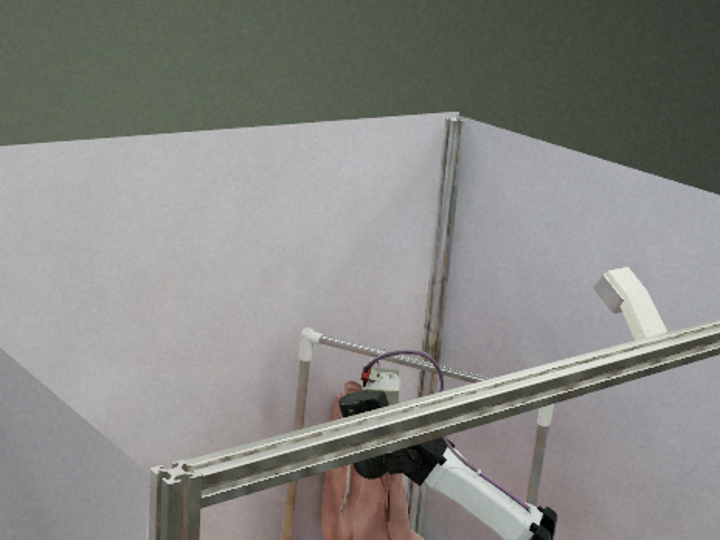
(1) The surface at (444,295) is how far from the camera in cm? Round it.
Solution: 258
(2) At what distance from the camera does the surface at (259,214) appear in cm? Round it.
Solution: 227
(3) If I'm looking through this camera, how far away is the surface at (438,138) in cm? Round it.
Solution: 248
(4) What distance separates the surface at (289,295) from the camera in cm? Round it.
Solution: 237
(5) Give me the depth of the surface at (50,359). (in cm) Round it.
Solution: 209
